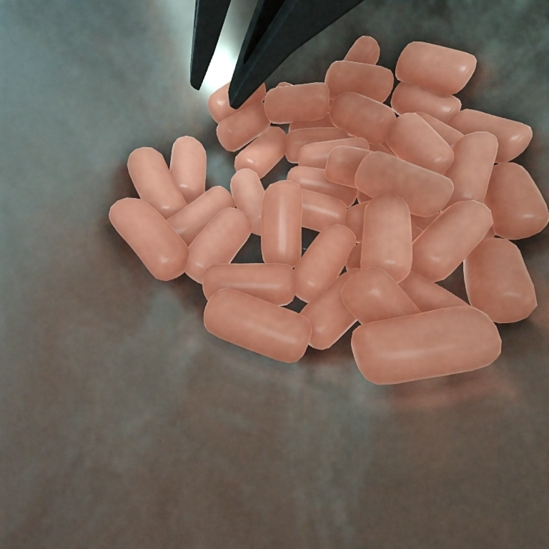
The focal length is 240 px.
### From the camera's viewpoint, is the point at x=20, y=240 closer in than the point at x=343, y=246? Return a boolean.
True

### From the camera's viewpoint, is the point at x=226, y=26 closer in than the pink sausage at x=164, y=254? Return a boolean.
False

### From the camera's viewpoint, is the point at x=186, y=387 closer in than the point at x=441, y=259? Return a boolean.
True

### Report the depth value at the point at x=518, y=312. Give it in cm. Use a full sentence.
The camera is separated from the point at x=518, y=312 by 8.1 cm.

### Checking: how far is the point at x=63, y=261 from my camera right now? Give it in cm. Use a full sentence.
As far as I can tell, the point at x=63, y=261 is 7.2 cm from the camera.

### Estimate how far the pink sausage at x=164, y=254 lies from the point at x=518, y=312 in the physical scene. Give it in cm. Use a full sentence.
The point at x=518, y=312 and the pink sausage at x=164, y=254 are 12.8 cm apart.

